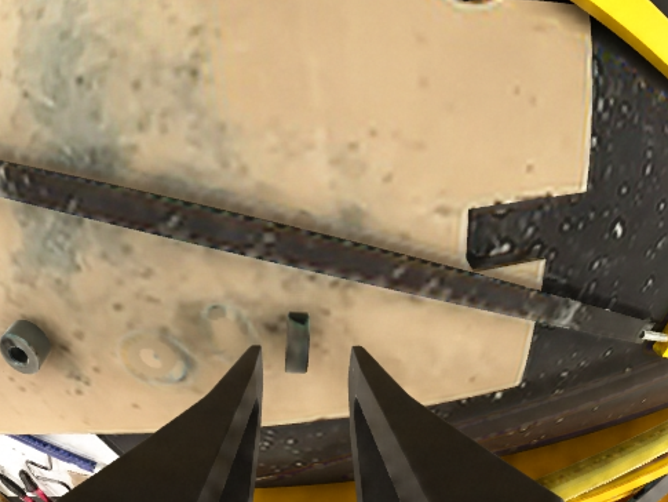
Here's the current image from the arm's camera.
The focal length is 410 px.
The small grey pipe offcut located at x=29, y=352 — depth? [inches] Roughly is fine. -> Approximately 5 inches.
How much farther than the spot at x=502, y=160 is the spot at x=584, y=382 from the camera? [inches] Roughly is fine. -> Approximately 2 inches.
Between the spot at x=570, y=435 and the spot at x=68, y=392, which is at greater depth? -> The spot at x=570, y=435.
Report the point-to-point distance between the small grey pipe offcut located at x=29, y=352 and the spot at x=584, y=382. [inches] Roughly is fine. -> Approximately 9 inches.
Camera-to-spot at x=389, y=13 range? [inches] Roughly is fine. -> Approximately 4 inches.
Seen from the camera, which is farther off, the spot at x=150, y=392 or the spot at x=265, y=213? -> The spot at x=150, y=392.
